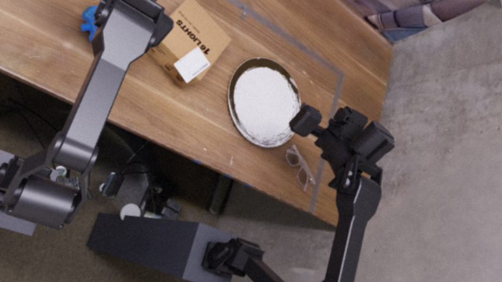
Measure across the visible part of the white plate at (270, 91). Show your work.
Actual span: about 26.1 cm
Edges: (264, 57), (264, 146)
Span in pixels = 146 - 57 = 89 px
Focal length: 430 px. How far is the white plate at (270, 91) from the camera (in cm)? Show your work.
Distance = focal length * actual span / span in pixels = 430 * 26.1 / 89 = 126.1 cm
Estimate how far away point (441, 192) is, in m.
1.242
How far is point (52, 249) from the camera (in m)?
1.680
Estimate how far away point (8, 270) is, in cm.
158.9
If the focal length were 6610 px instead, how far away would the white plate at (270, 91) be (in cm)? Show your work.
Distance = focal length * actual span / span in pixels = 6610 * 26.1 / 89 = 1938.4 cm
